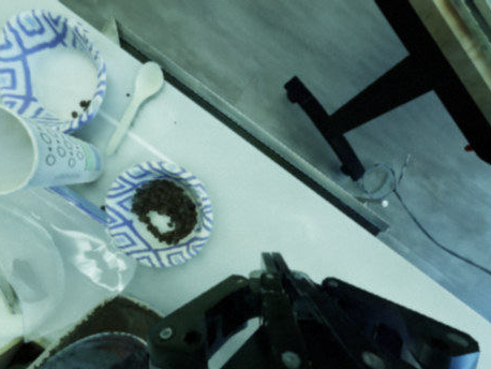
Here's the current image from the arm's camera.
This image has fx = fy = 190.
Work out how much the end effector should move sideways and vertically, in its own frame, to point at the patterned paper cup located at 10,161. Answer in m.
0.298 m left, then 0.090 m up
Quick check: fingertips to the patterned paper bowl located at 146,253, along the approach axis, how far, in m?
Roughly 0.121 m
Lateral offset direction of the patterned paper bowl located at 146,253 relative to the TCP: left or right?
Left
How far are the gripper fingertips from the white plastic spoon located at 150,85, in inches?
Roughly 11.7 in
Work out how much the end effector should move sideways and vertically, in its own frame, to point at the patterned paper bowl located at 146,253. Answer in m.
0.159 m left, then 0.041 m down
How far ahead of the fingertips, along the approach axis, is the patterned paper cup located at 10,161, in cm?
Roughly 8.8 cm
